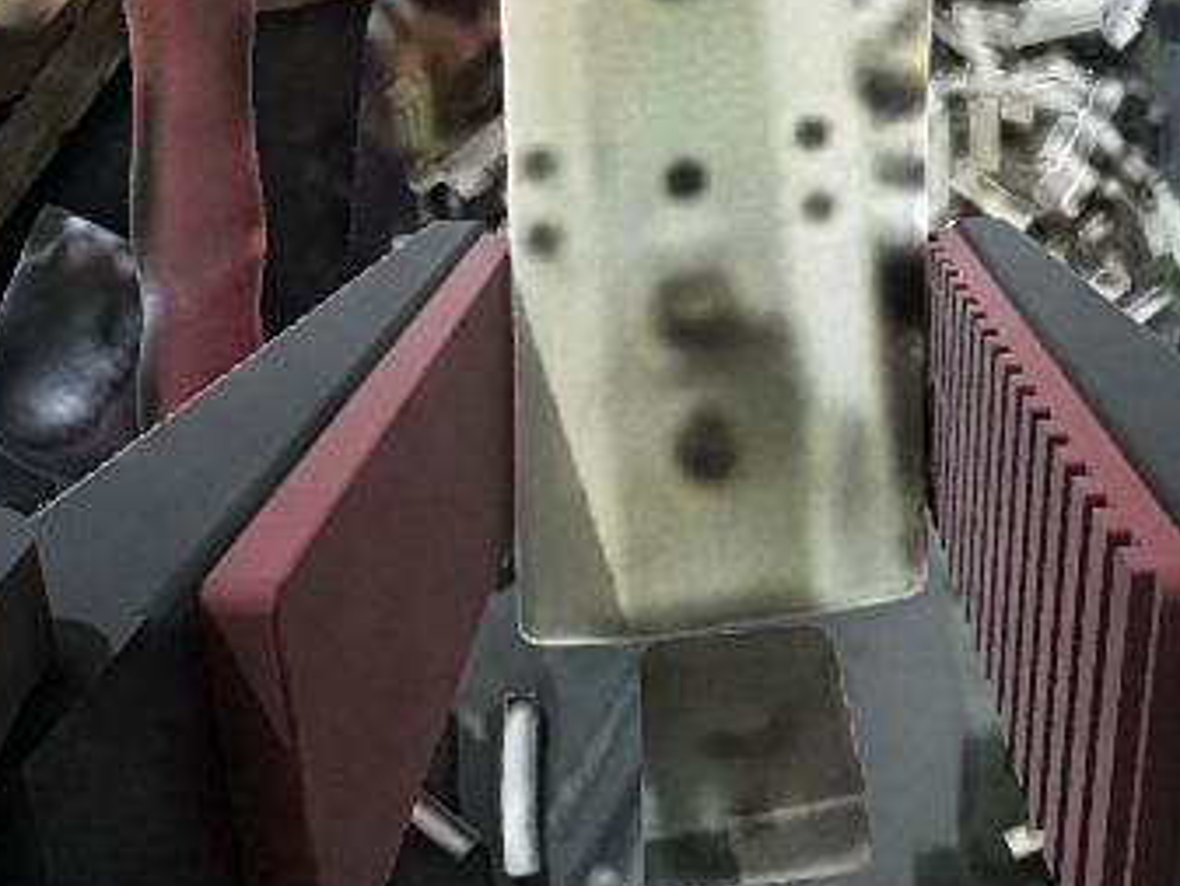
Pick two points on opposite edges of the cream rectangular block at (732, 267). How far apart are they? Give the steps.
Real size ≈ 3.3 cm
Edge pixels: (511, 267), (927, 267)
Size in the image = 927 − 511 = 416 px
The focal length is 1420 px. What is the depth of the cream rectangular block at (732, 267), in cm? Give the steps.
Distance = focal length × real size ÷ size in the image = 1420 × 3.3 ÷ 416 = 11.3 cm
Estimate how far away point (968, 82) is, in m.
0.205
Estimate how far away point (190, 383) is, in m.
0.166
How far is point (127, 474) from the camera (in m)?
0.064
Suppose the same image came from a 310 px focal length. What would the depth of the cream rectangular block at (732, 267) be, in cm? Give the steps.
Distance = focal length × real size ÷ size in the image = 310 × 3.3 ÷ 416 = 2.5 cm
